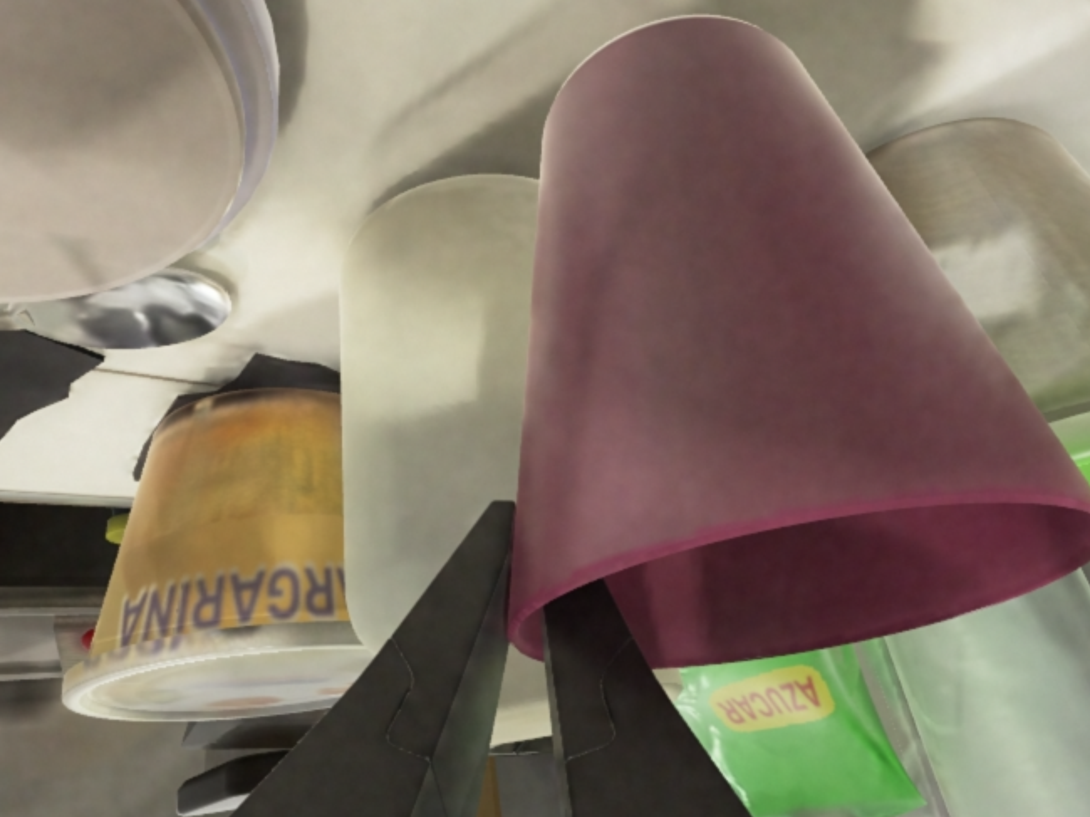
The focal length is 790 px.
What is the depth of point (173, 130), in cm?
18.1
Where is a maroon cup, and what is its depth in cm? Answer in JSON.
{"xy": [802, 321], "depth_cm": 10.0}
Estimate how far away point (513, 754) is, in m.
0.485
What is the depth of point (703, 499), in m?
0.089
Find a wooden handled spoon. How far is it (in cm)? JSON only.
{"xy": [173, 309], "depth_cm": 27.0}
